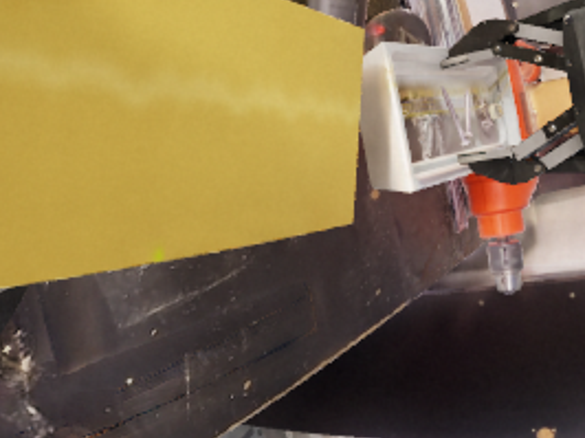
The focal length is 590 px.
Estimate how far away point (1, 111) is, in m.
0.113
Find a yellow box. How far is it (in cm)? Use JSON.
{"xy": [82, 89], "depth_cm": 13.1}
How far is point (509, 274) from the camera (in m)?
0.493
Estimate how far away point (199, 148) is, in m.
0.167
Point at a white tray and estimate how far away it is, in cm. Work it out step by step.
Pixel: (410, 115)
Endpoints: (425, 46), (449, 180)
Size in pixels = sqrt((449 - 425)**2 + (180 - 46)**2) = 136 px
Actual size ~ 7.7 cm
Distance from the camera = focal length * actual size / size in pixels = 590 * 7.7 / 136 = 33.4 cm
